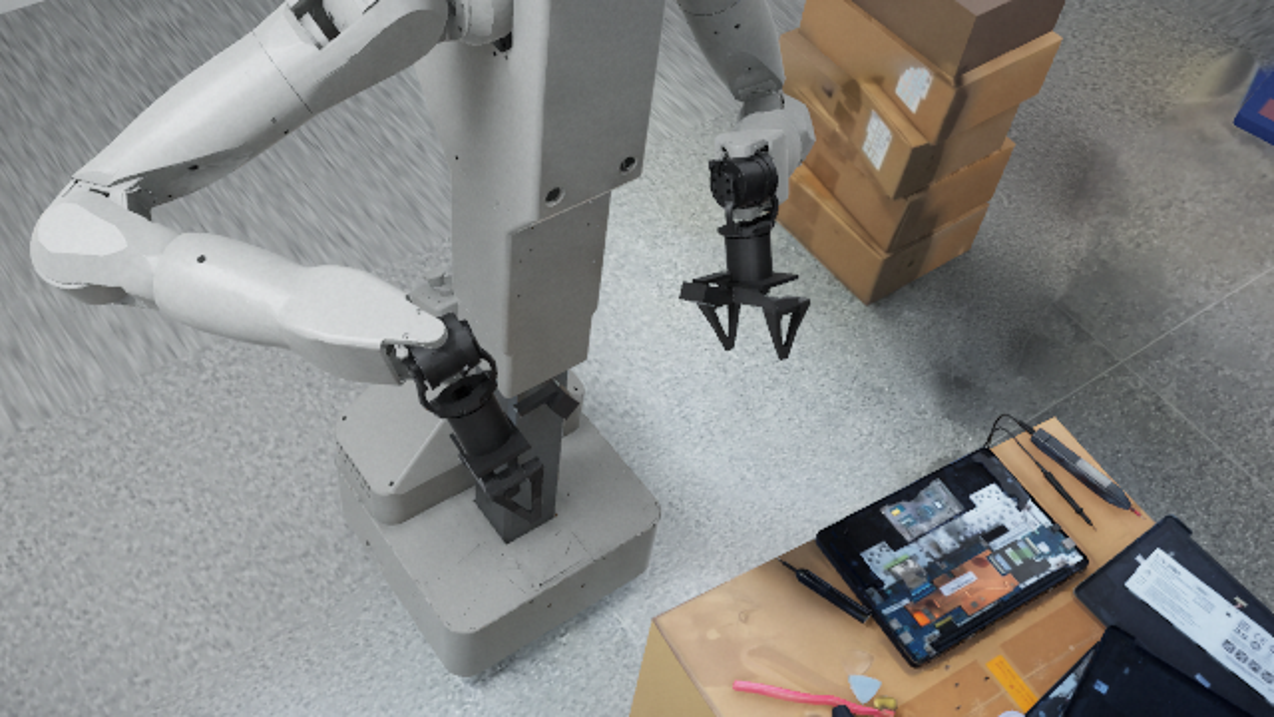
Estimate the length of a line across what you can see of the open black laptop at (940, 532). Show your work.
Physical size ≈ 20.9 cm
Edge pixels: (911, 482), (994, 623)
Size in pixels = √((994 - 911)² + (623 - 482)²) = 164 px
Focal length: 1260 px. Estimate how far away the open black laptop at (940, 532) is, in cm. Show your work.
Depth = focal length · physical size / size in pixels = 1260 · 20.9 / 164 = 160.6 cm
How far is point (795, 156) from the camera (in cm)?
172.6
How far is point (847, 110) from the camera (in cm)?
302.2
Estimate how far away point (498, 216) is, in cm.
174.1
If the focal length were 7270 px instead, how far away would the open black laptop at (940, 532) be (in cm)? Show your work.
Depth = focal length · physical size / size in pixels = 7270 · 20.9 / 164 = 926.5 cm
